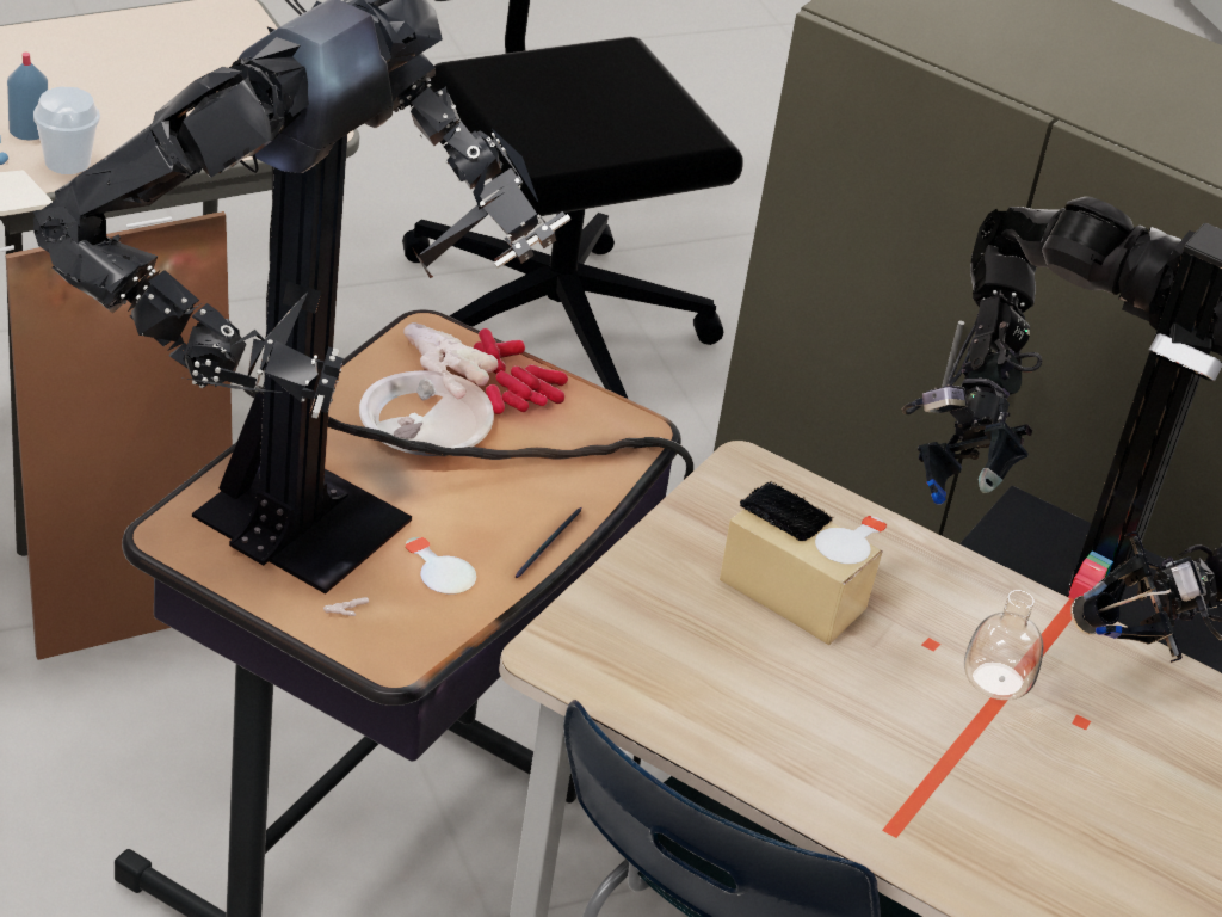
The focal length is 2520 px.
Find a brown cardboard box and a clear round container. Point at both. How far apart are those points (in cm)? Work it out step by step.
Brown cardboard box: at (798, 571), depth ~ 321.4 cm
Clear round container: at (997, 652), depth ~ 315.0 cm
Offset across the image ~ 26.2 cm
Depth offset = 321.4 - 315.0 = 6.4 cm
Total distance = sqrt(offset across the image**2 + depth offset**2) = sqrt(26.2**2 + 6.4**2) = 27.0 cm
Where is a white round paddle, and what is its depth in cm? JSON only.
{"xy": [838, 546], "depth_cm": 323.2}
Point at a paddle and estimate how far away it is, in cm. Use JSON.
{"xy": [457, 577], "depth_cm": 324.2}
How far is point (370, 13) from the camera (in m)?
2.904
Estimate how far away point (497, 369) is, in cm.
358.0
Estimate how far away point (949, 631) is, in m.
3.289
